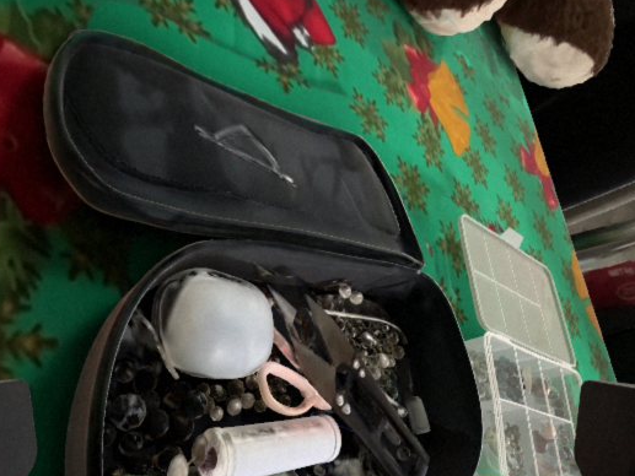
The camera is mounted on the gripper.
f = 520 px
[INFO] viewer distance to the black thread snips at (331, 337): 22.8cm
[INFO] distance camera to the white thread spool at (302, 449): 19.7cm
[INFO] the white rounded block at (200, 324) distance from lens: 17.9cm
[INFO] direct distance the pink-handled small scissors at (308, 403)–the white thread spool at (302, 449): 2.0cm
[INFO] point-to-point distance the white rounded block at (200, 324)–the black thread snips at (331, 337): 6.9cm
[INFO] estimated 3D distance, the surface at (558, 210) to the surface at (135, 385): 55.2cm
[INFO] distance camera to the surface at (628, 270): 67.2cm
